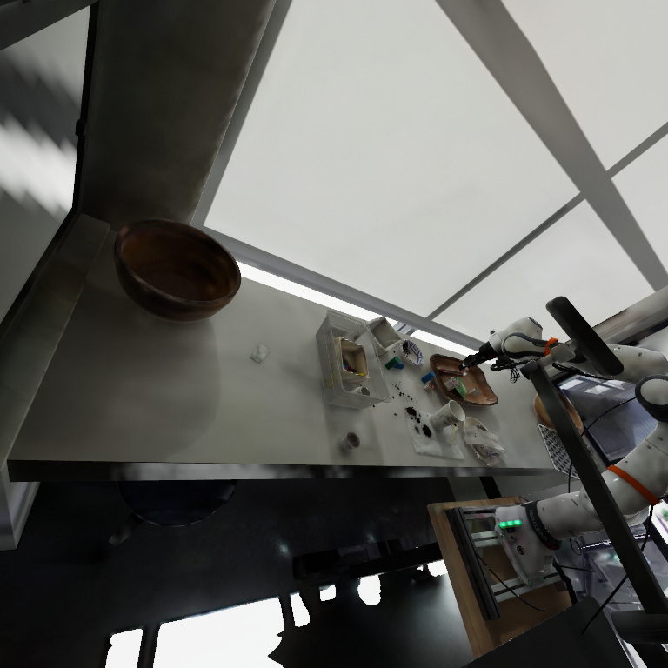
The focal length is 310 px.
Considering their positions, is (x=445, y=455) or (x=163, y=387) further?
(x=445, y=455)

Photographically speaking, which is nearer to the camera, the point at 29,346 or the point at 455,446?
the point at 29,346

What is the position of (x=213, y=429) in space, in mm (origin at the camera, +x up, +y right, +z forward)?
(-225, -285, 738)

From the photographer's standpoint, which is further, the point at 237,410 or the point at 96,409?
the point at 237,410

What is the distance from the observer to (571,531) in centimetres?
91.6

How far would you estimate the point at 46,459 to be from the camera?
54.0cm

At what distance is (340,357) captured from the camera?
1.043 m

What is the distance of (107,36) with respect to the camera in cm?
61.1

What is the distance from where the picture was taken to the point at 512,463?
1449mm

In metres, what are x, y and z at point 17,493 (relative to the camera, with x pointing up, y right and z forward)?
(-0.357, -0.707, 0.698)

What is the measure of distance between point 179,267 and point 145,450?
52.6cm

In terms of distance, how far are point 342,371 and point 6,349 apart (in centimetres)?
78.3

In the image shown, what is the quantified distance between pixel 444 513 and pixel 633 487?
0.500 metres

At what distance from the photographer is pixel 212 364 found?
83.9cm

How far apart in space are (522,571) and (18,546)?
159.6 cm

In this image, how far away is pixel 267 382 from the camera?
0.909 m

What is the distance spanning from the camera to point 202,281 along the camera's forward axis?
941 millimetres
